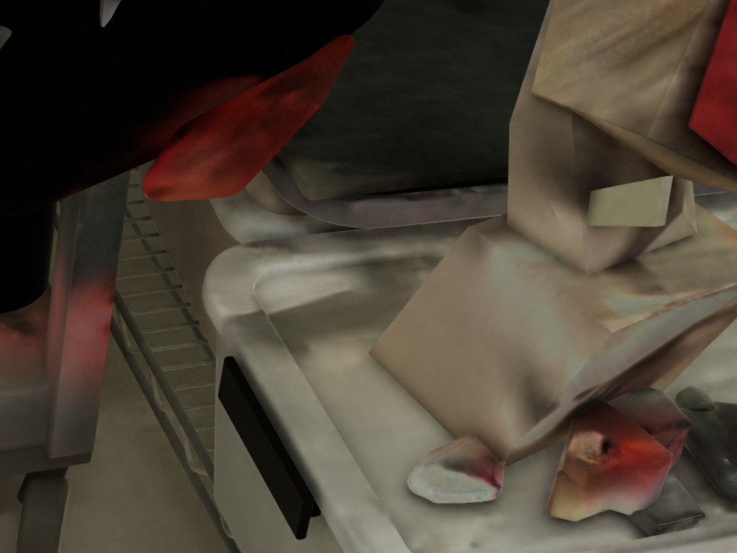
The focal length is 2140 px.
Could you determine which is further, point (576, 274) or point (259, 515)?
point (259, 515)

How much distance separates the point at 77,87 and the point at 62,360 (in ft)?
0.651

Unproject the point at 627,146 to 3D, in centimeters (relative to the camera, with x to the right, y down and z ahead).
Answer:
(12.7, -6.4, 105.1)

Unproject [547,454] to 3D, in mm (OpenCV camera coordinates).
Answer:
(96, 95, 1146)

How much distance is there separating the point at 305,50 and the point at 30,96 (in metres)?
0.153

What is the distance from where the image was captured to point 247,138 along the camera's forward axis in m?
1.184

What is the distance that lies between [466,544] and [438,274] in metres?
0.143

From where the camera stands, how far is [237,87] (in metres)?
1.181

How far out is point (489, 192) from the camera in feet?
4.147

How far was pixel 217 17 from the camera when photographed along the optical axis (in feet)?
3.812

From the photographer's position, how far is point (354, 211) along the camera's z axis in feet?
4.047

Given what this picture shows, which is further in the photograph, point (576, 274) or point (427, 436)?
point (427, 436)

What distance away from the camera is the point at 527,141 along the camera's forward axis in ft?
3.410

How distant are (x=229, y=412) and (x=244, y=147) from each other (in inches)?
5.80

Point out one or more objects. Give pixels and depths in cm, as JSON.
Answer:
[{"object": "light brown box", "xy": [476, 336], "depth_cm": 110.9}]

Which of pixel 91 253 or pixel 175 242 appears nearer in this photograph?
pixel 91 253

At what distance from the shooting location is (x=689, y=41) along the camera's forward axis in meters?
0.995

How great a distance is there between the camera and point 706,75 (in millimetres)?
983
